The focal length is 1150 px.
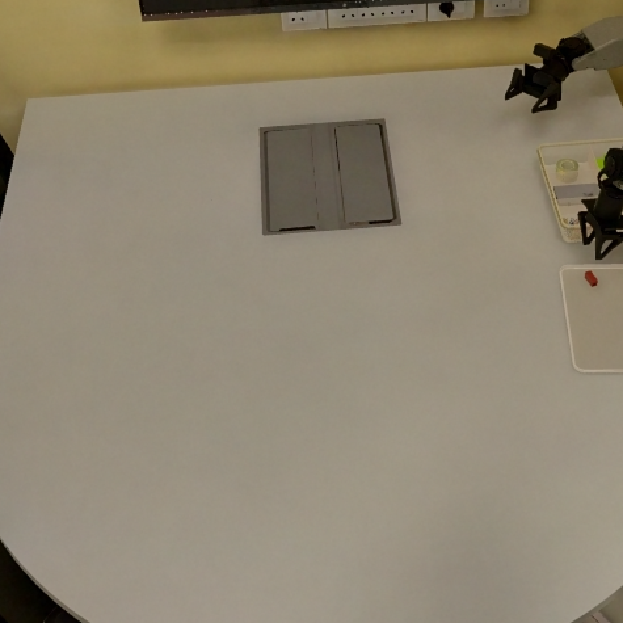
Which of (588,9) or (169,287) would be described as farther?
(588,9)

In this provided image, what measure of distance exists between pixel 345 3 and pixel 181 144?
20.68 inches

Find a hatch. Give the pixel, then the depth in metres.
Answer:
(358, 190), 2.667 metres

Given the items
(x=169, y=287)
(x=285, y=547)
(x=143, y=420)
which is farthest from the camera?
(x=169, y=287)

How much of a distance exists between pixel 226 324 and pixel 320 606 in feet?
2.238

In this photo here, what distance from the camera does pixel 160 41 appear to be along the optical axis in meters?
2.899

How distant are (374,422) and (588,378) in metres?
0.430

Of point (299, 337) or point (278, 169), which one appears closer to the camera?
point (299, 337)

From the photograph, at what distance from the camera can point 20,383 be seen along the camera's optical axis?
231.6 centimetres

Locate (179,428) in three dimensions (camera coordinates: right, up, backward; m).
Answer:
(-0.250, -0.221, -2.212)

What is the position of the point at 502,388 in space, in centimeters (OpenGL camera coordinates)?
(37.2, -15.0, -222.9)

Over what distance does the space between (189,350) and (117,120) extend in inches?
32.78

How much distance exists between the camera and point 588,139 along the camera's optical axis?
2755mm

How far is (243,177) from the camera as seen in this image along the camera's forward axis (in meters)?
2.727

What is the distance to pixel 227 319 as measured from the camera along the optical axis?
2405 mm

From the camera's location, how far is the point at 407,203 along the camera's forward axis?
103.44 inches

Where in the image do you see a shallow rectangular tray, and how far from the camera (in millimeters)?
(619,294), 2380 millimeters

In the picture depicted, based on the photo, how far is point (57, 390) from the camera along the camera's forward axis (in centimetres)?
229.8

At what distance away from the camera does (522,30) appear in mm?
2919
